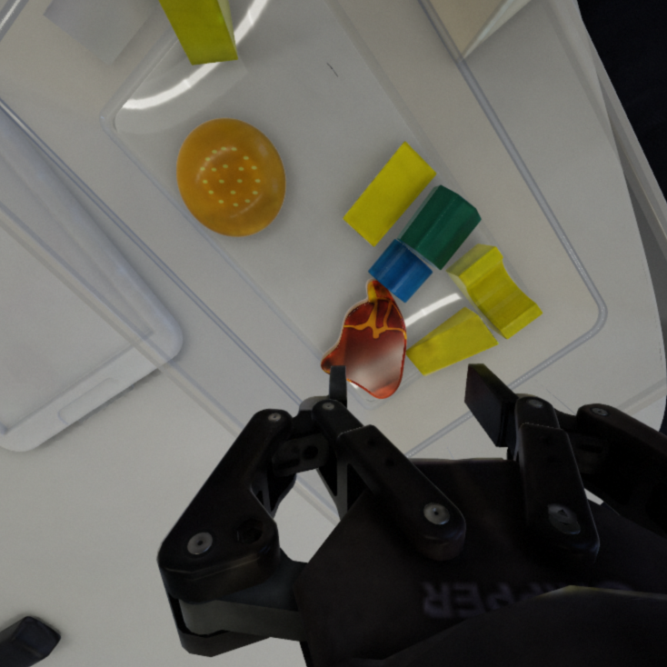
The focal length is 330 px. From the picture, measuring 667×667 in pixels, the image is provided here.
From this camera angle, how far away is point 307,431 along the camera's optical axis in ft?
0.374

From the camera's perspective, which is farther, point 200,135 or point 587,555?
point 200,135

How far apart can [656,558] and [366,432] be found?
2.56 inches

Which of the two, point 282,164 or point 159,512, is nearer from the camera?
point 282,164

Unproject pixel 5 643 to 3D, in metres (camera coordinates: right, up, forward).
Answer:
(-0.349, -0.331, 0.356)

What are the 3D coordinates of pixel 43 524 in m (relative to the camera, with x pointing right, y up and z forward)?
(-0.287, -0.189, 0.332)

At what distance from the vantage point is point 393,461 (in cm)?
8.4

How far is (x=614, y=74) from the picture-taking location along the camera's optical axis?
834 millimetres

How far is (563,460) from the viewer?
83 millimetres

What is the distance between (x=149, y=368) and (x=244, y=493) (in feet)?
0.728

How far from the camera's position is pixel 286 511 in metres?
0.325

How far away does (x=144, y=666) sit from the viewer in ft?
1.326

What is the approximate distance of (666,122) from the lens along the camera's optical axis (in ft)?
2.842

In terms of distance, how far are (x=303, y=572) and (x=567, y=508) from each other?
0.184 ft

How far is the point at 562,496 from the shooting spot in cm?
7.2

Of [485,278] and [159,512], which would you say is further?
[159,512]

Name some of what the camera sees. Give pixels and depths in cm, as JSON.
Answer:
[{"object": "blue block", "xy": [393, 261], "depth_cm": 23.1}, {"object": "orange toy", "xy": [238, 172], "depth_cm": 21.0}, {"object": "yellow block", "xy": [369, 207], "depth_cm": 21.9}, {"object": "yellow toy", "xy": [210, 9], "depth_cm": 17.7}, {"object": "black bar", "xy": [35, 635], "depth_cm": 36.6}, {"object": "yellow ramp", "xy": [459, 336], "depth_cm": 24.3}]
